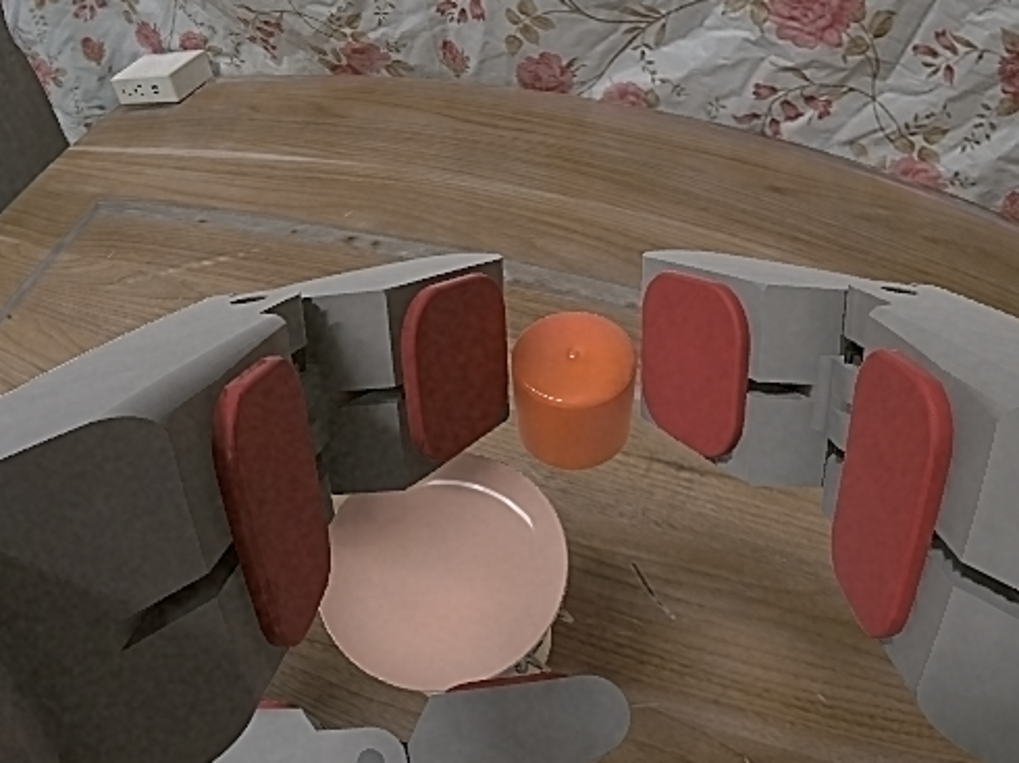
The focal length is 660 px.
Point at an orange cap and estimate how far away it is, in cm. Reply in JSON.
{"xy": [579, 400], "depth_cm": 13.0}
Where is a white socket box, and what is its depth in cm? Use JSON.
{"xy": [132, 90], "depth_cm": 65.0}
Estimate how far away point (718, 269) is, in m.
0.11
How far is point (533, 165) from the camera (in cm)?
53.1
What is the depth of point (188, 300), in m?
0.46
